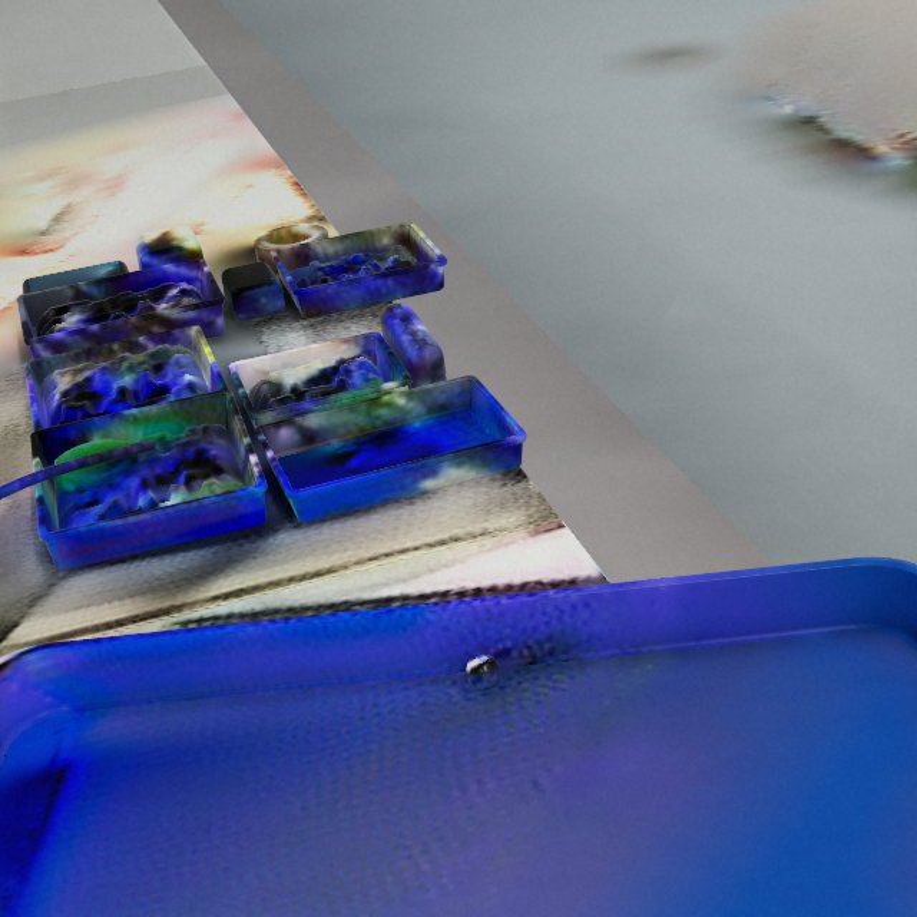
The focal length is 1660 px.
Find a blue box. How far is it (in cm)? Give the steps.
Location: (380, 239)
Opposite edges: (284, 285), (441, 253)
Size in the image = sqrt((441 - 284)^2 + (285 - 253)^2) = 160 px
Physical size ≈ 11.5 cm
Depth = focal length * physical size / size in the image = 1660 * 11.5 / 160 = 119.3 cm
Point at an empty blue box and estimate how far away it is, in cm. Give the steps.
Location: (360, 466)
Opposite edges: (275, 475), (511, 416)
Size in the image = sqrt((511 - 275)^2 + (475 - 416)^2) = 243 px
Physical size ≈ 13.7 cm
Depth = focal length * physical size / size in the image = 1660 * 13.7 / 243 = 93.6 cm
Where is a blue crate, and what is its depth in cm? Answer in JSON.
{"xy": [85, 540], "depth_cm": 87.0}
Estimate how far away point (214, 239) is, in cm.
135.4
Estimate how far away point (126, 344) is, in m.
1.114
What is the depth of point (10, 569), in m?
0.887
